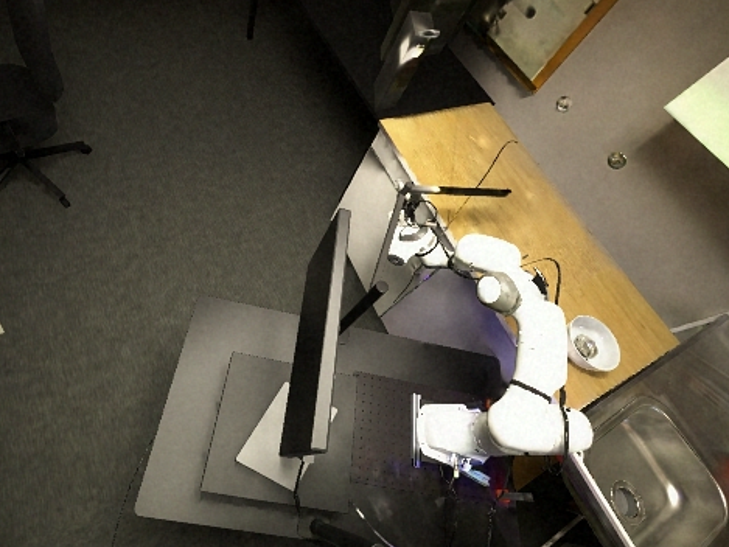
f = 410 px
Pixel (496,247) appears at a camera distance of 1.19 m.
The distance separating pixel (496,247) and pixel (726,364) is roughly 1.18 m.
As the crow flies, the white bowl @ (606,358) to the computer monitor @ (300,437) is 1.17 m.
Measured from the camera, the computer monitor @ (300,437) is 0.76 m away.
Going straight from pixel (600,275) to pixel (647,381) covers 0.39 m.
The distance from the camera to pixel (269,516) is 1.14 m.
